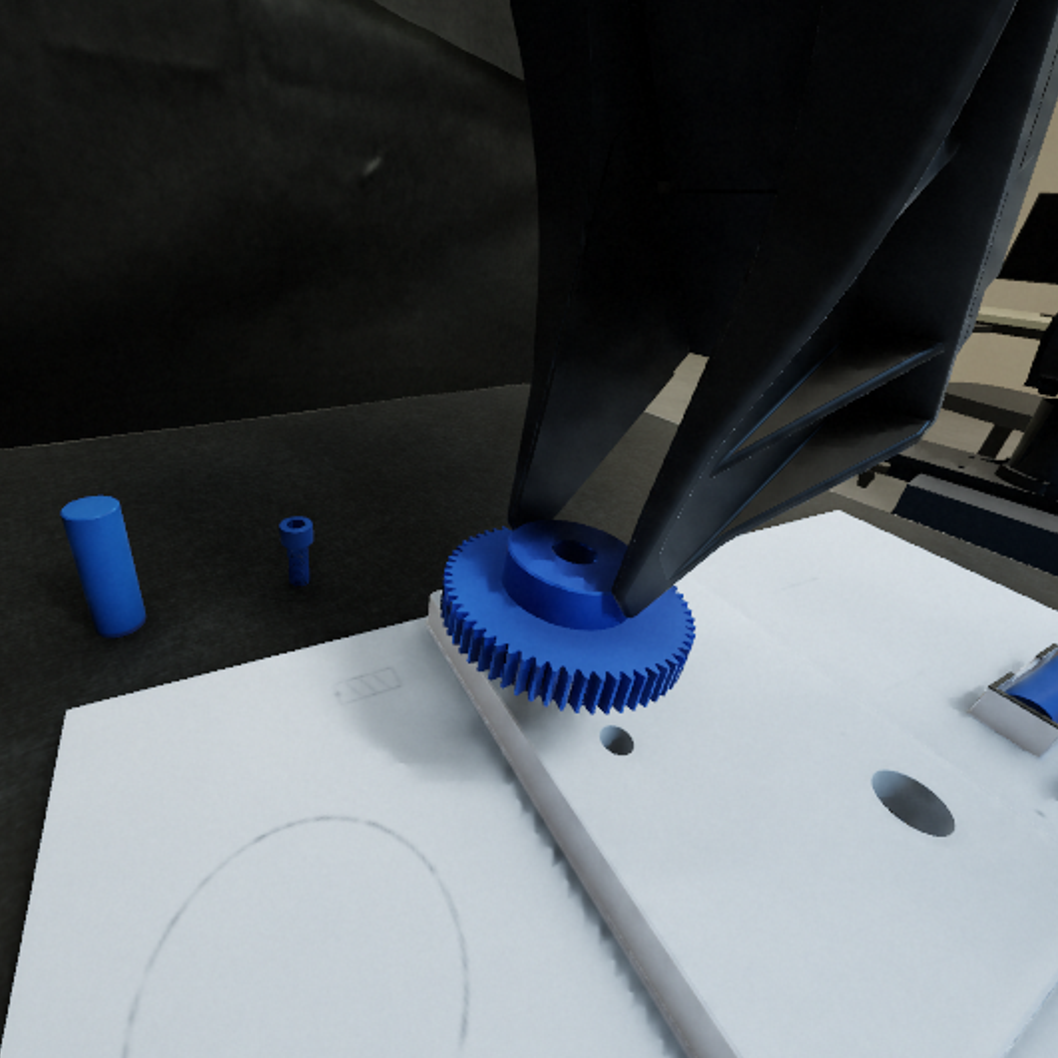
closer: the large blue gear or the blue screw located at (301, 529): the large blue gear
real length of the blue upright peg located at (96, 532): 5.1 cm
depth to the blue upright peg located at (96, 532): 16.5 cm
